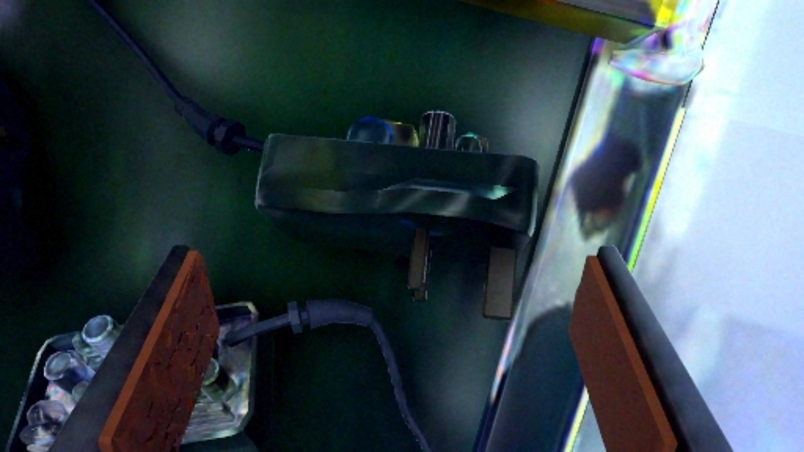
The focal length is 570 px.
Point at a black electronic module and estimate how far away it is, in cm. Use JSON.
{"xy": [311, 181], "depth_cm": 14.5}
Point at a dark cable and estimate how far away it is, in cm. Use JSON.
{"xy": [333, 308], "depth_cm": 17.7}
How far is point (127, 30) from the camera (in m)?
0.192
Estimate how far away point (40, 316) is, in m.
0.212
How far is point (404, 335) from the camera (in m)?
0.197
